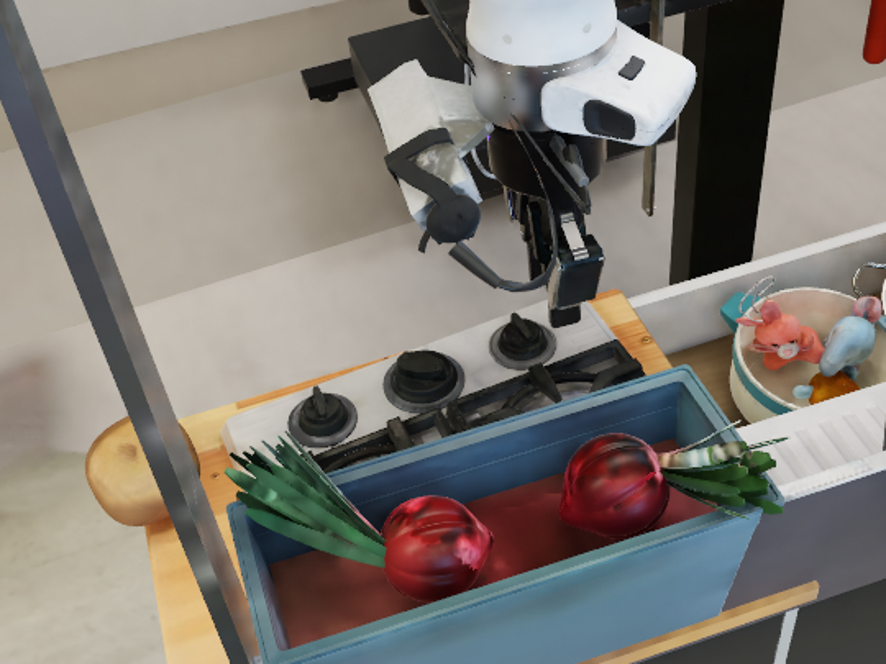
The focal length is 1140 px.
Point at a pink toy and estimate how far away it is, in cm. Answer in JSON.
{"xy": [804, 345], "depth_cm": 89.7}
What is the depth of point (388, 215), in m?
1.919
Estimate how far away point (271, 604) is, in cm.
56.6
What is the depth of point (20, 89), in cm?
36.0
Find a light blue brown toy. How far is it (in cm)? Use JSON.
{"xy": [840, 350], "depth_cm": 88.0}
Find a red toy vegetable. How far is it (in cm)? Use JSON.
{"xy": [594, 489], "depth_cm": 57.1}
